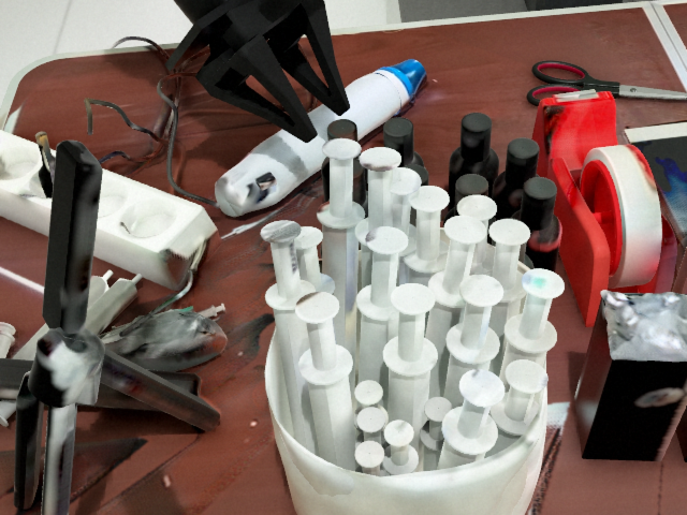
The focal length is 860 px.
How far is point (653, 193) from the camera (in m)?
0.51
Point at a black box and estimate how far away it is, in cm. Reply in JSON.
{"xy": [631, 417], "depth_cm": 46.6}
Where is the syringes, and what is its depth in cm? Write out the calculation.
Location: (423, 377)
Endpoints: (295, 310), (491, 308)
Apparent size = sqrt((491 - 295)^2 + (310 - 308)^2) = 196 px
True size: about 8.7 cm
Distance = focal length * true size / apparent size = 860 * 8.7 / 196 = 38.2 cm
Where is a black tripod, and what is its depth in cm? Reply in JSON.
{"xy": [81, 353], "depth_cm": 39.8}
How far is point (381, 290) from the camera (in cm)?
40.0
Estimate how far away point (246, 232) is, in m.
0.65
